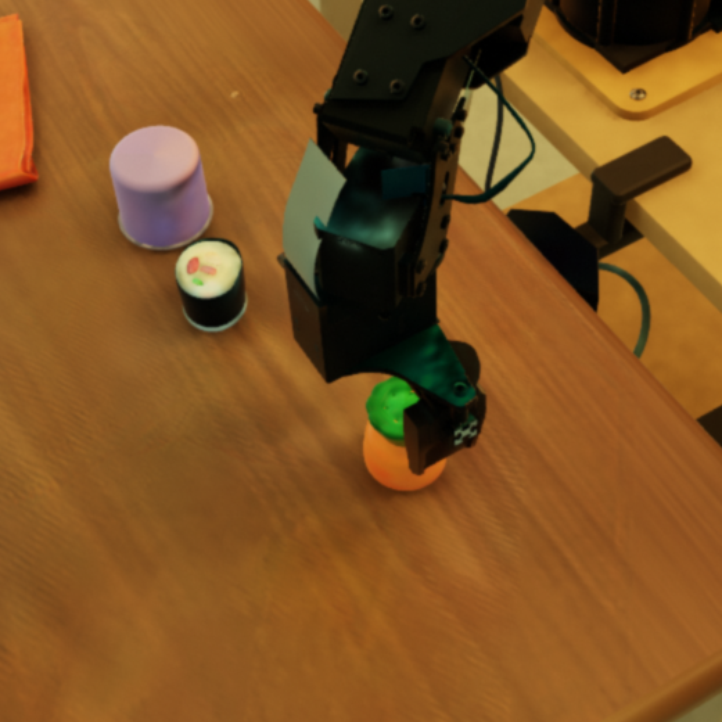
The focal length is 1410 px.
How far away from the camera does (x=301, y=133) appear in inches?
29.79

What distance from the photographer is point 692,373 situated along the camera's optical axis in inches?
52.65

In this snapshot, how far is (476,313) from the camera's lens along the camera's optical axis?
2.236 ft

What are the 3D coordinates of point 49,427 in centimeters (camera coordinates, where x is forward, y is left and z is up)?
(65.1, 14.4, -3.1)

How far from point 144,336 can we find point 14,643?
0.162m

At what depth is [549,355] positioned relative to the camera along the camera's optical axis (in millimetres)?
666

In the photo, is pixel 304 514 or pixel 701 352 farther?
pixel 701 352

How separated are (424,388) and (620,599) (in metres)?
0.134

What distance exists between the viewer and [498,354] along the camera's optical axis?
26.27 inches

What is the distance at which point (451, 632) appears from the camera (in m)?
0.588

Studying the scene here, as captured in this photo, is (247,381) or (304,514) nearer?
(304,514)

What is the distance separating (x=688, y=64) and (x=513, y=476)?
0.282 meters

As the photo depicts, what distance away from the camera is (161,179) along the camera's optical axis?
0.677 m

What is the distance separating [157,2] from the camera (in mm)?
826

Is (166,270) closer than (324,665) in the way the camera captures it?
No

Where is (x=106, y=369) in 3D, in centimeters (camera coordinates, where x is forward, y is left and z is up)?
(66.9, 12.1, -0.4)

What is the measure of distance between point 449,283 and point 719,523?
16.9 centimetres
